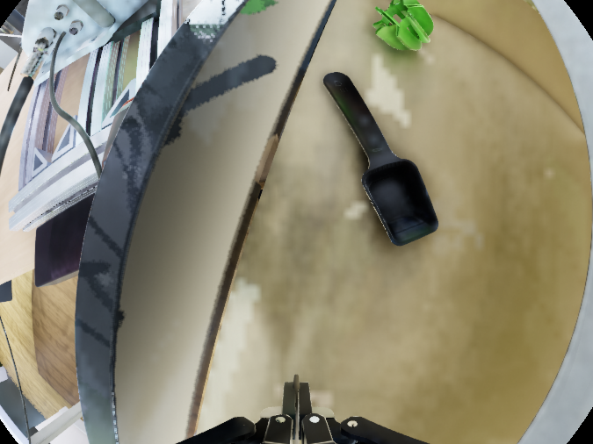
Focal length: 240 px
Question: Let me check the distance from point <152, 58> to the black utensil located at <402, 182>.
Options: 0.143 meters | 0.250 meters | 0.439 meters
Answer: 0.250 meters

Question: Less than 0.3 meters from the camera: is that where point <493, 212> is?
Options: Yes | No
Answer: Yes

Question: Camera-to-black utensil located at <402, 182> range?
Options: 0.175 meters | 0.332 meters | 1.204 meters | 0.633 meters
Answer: 0.175 meters

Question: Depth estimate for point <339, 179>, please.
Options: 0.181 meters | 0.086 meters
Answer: 0.181 meters

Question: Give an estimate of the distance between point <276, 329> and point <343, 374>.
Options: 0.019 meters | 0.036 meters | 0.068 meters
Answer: 0.068 meters

